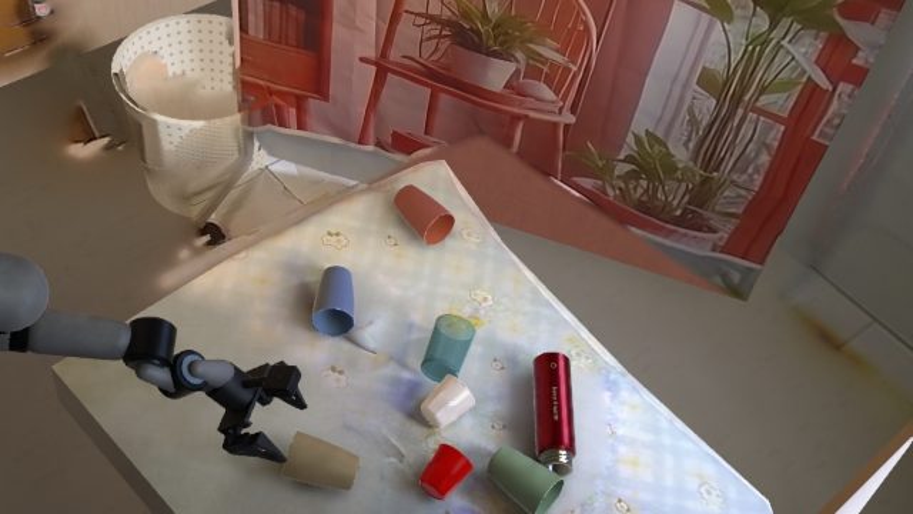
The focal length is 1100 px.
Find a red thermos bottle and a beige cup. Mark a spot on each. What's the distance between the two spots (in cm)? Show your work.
Red thermos bottle: pixel (558, 376), depth ≈ 175.5 cm
Beige cup: pixel (315, 470), depth ≈ 160.8 cm
Difference in the image plane ≈ 38.8 cm
Depth difference = 175.5 - 160.8 = 14.7 cm
Distance = sqrt(difference in the image plane^2 + depth difference^2) = sqrt(38.8^2 + 14.7^2) = 41.5 cm
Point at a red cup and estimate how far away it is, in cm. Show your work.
Pixel: (434, 480)
Edge pixels: (423, 489), (460, 452)
Apparent size = sqrt((460 - 423)^2 + (489 - 452)^2) = 52 px
Physical size ≈ 7.9 cm
Depth = focal length * physical size / apparent size = 1100 * 7.9 / 52 = 167.1 cm
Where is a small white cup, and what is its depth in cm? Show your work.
Pixel: (441, 400)
Edge pixels: (428, 422), (464, 385)
Apparent size = sqrt((464 - 428)^2 + (422 - 385)^2) = 52 px
Physical size ≈ 8.4 cm
Depth = focal length * physical size / apparent size = 1100 * 8.4 / 52 = 177.7 cm
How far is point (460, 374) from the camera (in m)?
1.808
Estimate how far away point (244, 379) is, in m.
1.528
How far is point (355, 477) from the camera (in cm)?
166.7
